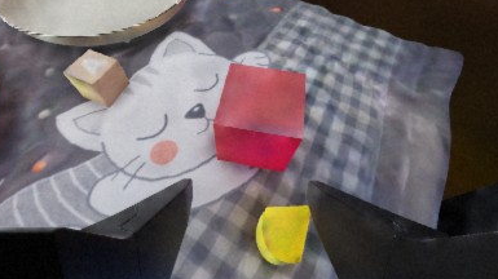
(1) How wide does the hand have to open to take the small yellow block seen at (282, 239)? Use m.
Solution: 0.027m
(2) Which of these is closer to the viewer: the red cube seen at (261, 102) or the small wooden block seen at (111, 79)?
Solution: the red cube
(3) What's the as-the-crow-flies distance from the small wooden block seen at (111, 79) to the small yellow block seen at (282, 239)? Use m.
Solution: About 0.170m apart.
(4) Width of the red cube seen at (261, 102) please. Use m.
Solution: Just about 0.049m.
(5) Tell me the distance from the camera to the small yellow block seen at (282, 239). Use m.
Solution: It's roughly 0.118m from the lens.
